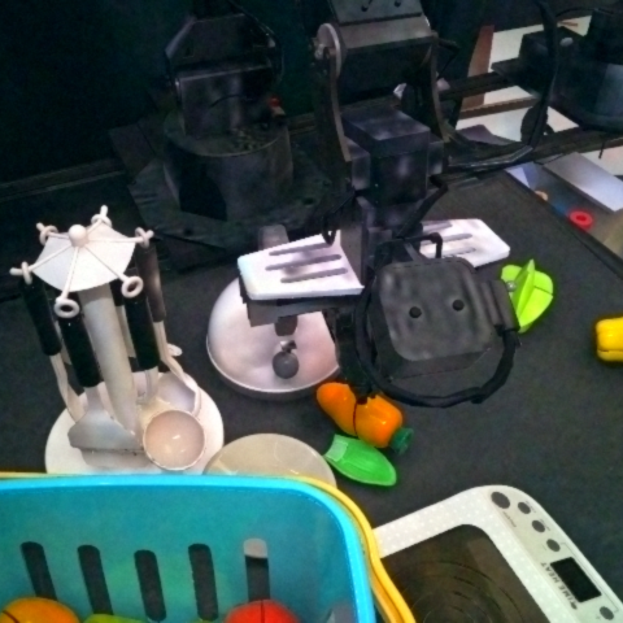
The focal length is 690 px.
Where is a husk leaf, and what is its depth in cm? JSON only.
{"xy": [377, 470], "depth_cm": 51.4}
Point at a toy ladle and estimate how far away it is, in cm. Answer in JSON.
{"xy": [177, 449], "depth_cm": 48.8}
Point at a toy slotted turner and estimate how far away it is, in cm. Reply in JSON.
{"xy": [95, 439], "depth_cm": 45.7}
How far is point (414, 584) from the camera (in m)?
0.419
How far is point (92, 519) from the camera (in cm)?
38.0
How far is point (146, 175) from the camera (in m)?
0.753
